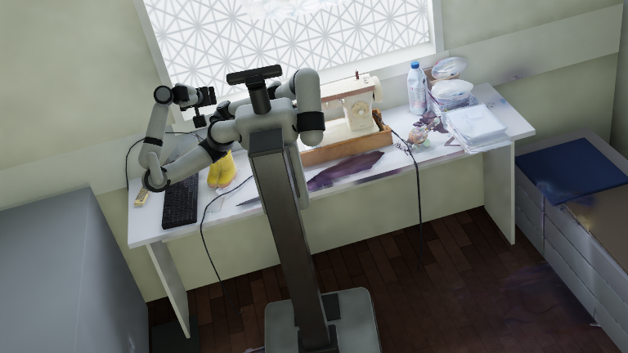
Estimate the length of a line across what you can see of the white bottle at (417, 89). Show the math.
Real size ≈ 21.3 cm
Edges: (415, 68), (420, 114)
Size in pixels = √((420 - 415)² + (114 - 68)²) = 46 px
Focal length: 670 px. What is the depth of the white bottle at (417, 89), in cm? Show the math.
Depth = focal length · real size / size in pixels = 670 · 21.3 / 46 = 310.2 cm
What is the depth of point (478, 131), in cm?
267.1
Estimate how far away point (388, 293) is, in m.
3.13
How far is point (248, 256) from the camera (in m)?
3.36
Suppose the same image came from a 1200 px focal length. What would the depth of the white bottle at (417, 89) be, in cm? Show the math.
Depth = focal length · real size / size in pixels = 1200 · 21.3 / 46 = 555.7 cm
